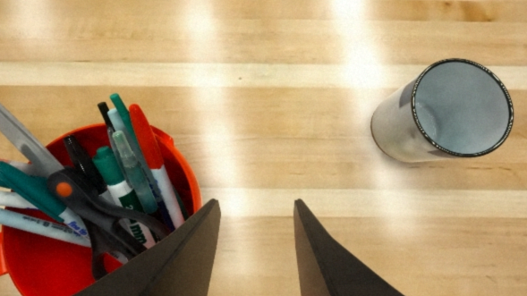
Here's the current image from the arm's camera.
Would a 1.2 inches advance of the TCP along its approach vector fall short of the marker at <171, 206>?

Yep.

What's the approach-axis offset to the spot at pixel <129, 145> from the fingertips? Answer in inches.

Looks like 3.2 inches.

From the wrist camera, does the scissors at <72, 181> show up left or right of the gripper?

Pretty sure it's left.

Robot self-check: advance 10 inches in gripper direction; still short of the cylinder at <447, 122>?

Nope.

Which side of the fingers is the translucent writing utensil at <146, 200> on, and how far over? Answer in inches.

Close to 3.6 inches left.

